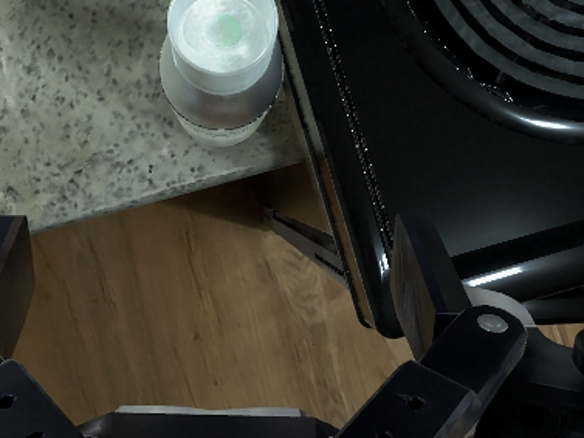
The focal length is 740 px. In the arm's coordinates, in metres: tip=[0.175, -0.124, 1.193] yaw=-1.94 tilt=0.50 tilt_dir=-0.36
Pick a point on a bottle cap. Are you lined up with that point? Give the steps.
Bottle cap: pixel (214, 19)
Where the gripper would land: (217, 193)
Gap right in the picture ~ -0.001 m
Gap up in the picture ~ 0.060 m
Picture right, in the arm's axes = (cos(yaw), sin(yaw)) = (cos(-1.94), sin(-1.94)) = (-0.361, -0.933)
Picture up, in the arm's axes = (-sin(yaw), cos(yaw)) = (0.933, -0.361)
Move = gap right * picture right + gap up * picture up = -0.001 * (-0.361, -0.933) + 0.060 * (0.933, -0.361) = (0.056, -0.021) m
Goal = tip + move = (0.175, -0.124) + (0.056, -0.021) = (0.231, -0.145) m
Distance to move = sqrt(0.056**2 + (-0.021)**2) = 0.060 m
Lined up (within 0.02 m)? 0.060 >= 0.02, so no
